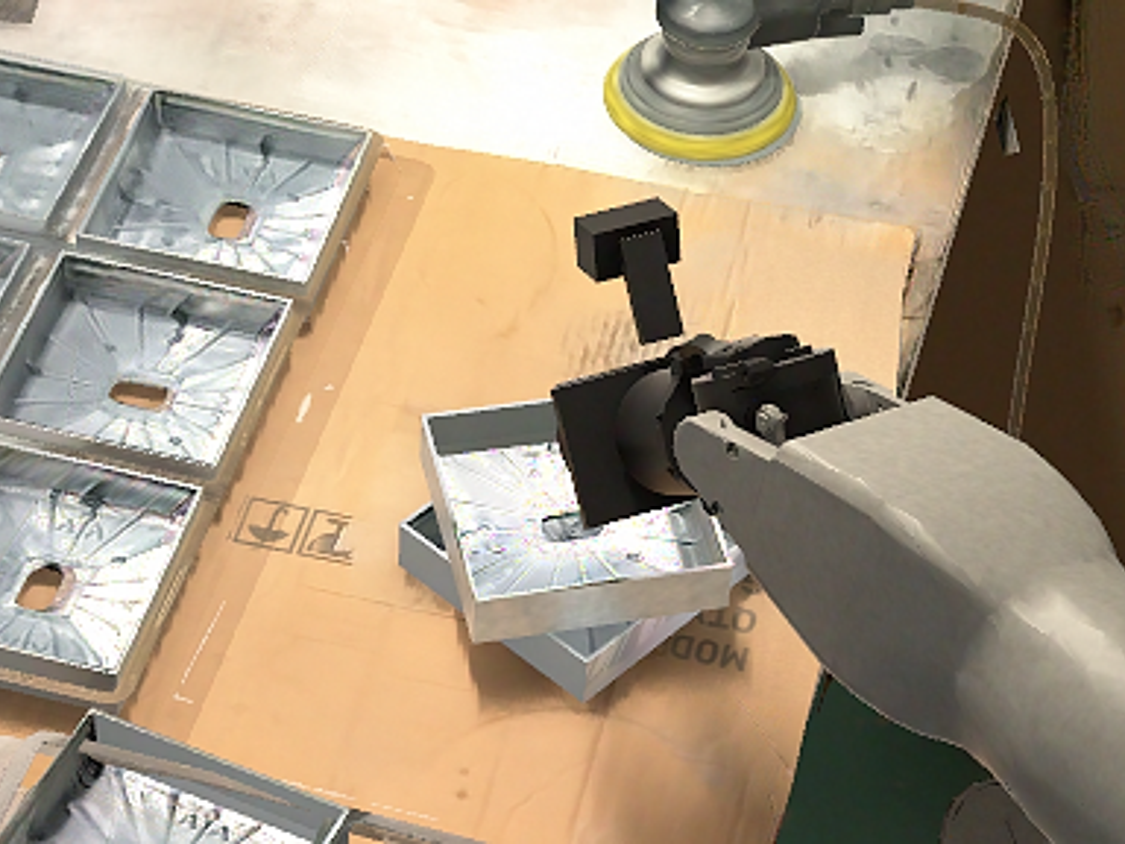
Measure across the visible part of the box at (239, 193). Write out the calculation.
True size ≈ 13.6 cm
Opposite edges: (111, 167), (342, 214)
Apparent size = √((342 - 111)² + (214 - 167)²) = 236 px
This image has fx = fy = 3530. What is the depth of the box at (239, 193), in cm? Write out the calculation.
Distance from the camera = focal length × true size / apparent size = 3530 × 13.6 / 236 = 203.4 cm
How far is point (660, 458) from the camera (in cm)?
154.0
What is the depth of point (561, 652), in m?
1.747
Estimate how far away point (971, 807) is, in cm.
232.2
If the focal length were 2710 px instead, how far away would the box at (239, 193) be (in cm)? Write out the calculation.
Distance from the camera = focal length × true size / apparent size = 2710 × 13.6 / 236 = 156.2 cm
